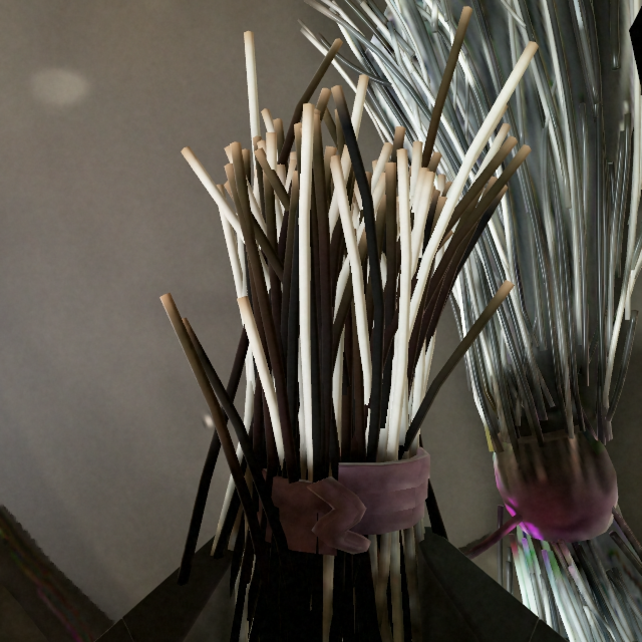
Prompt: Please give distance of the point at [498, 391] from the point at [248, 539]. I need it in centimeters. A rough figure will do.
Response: 9

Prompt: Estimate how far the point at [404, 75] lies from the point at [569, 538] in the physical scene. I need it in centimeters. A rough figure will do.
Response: 14

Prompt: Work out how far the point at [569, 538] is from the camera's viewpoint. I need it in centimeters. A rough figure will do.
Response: 15

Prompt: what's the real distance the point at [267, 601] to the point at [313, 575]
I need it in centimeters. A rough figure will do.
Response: 1

